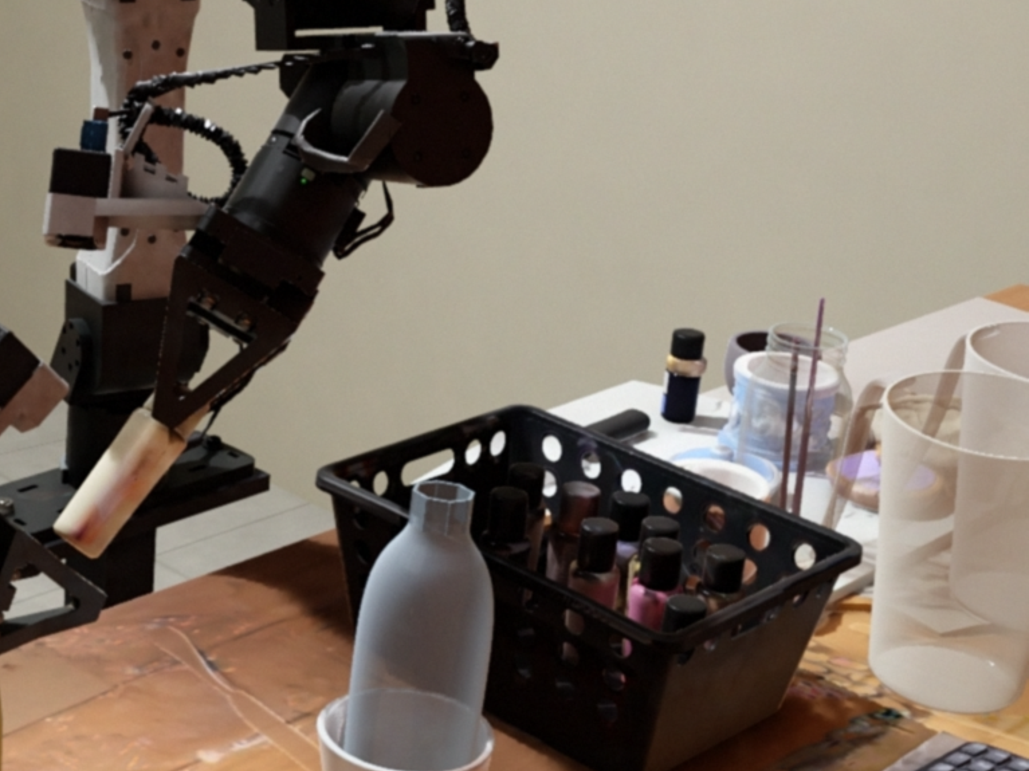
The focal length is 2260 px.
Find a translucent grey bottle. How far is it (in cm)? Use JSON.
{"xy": [424, 687], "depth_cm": 102.4}
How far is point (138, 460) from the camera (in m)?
1.096
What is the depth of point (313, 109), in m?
1.113
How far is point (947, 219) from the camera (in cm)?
257.4
